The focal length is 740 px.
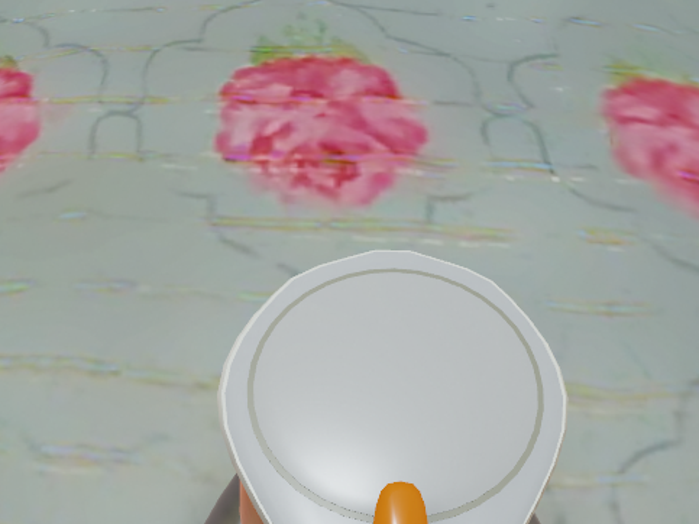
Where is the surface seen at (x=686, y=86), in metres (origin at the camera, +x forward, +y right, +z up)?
(0.287, 0.141, 0.078)

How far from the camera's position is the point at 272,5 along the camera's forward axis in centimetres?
30.4

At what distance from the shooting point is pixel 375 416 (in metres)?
0.102

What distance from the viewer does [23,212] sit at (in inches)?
9.80

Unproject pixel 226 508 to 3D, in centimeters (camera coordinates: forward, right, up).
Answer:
(15.8, -2.8, -5.5)

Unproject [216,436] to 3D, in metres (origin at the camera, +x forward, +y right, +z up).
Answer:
(0.207, -0.038, -0.050)

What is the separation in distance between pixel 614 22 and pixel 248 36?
0.517 feet

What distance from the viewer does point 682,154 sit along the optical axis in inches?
10.44

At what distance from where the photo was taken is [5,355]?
0.719 ft

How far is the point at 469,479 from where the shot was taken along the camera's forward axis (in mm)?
97

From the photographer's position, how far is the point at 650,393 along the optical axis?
215mm

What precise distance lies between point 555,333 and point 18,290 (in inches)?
6.92

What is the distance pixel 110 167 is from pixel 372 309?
0.176m

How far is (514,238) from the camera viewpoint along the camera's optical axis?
24.4 cm

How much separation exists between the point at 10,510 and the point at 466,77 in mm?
223

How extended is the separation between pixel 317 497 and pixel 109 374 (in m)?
0.139

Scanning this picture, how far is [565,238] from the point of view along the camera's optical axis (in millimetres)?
244

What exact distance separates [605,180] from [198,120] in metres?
0.150
